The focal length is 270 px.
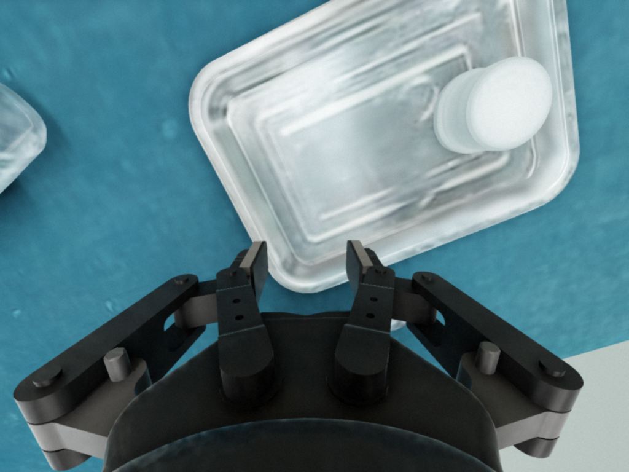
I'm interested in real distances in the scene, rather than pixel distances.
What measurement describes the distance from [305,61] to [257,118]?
0.053 meters

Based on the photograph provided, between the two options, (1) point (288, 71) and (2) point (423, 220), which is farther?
(2) point (423, 220)

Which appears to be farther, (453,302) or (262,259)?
(262,259)

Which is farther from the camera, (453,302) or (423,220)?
(423,220)

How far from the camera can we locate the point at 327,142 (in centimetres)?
20.8

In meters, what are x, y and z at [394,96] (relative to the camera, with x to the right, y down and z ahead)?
(0.060, -0.105, 0.199)

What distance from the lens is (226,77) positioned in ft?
0.593

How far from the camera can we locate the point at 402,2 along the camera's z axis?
17.5cm

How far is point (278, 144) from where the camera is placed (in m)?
0.207

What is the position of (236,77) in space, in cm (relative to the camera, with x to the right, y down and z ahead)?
(-5.4, -11.0, 18.3)

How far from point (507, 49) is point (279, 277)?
0.241m

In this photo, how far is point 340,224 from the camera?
9.02 inches

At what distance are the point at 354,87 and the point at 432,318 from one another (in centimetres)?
16.9

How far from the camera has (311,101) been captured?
198mm

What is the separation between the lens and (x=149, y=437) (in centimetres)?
5.2

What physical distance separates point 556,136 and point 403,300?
19.8 cm

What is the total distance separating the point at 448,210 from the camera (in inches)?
8.93

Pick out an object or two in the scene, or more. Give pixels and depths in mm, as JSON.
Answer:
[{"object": "small white jar", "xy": [454, 137], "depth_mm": 191}]
